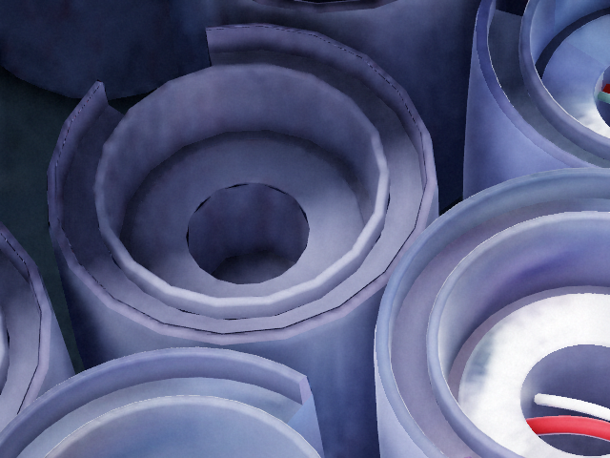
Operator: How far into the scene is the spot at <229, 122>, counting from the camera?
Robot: 47.3 cm
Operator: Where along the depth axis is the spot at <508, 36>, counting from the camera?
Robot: 46.6 cm
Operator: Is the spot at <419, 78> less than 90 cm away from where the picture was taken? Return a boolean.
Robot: true
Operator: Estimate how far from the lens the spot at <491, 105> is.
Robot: 45.0 cm
